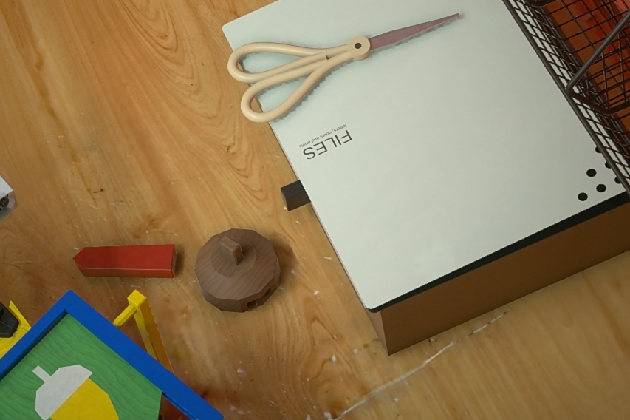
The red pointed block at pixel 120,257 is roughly 0.03 m across.
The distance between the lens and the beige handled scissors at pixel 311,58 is 1.65 m.
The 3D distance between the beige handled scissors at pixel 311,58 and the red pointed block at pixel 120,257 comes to 0.23 m.
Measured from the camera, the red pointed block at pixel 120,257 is 1.66 m away.
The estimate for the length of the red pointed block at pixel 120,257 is 0.09 m.
